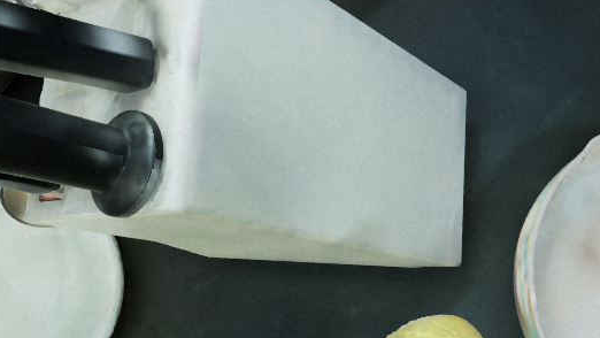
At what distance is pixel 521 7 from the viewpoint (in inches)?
10.71

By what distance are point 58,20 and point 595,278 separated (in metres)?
0.209

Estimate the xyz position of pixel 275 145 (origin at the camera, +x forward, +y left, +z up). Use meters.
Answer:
(0.156, 0.006, 0.006)

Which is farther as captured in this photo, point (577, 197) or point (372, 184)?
point (577, 197)

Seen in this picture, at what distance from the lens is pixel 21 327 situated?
27.2cm

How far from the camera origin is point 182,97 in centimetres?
13.8

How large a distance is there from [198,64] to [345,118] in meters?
0.054

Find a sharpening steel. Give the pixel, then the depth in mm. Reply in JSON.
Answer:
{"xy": [133, 140], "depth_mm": 135}

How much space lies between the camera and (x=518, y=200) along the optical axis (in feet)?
0.831

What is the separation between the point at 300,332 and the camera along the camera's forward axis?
0.256m

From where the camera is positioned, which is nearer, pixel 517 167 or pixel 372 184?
pixel 372 184

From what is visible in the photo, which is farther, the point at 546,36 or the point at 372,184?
the point at 546,36

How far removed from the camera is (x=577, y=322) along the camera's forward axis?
0.223 meters

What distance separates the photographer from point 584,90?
25.9 cm

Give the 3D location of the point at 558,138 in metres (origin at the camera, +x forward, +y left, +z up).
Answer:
(0.257, -0.115, 0.014)

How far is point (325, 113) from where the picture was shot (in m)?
0.173

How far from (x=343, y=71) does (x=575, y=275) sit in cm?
13.1
